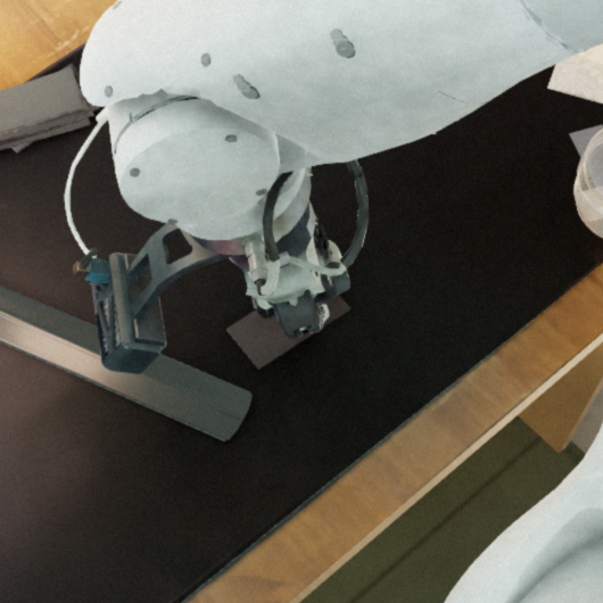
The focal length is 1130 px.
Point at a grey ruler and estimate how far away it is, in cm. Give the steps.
Location: (166, 379)
Opposite edges: (41, 360), (62, 311)
Apparent size = √((62 − 41)² + (360 − 311)²) = 53 px
Physical size ≈ 3.9 cm
Depth = focal length × physical size / apparent size = 1130 × 3.9 / 53 = 83.2 cm
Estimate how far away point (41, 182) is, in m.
0.84
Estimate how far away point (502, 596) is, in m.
0.38
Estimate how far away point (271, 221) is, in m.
0.56
